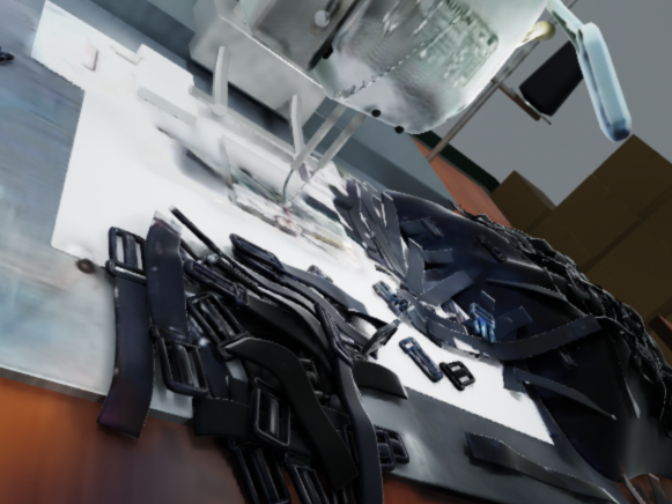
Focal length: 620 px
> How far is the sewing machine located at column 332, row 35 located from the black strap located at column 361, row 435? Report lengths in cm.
About 26.0 cm apart.
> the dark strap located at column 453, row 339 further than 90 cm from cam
No
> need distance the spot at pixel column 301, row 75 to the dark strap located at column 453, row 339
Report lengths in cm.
It's about 33.3 cm.
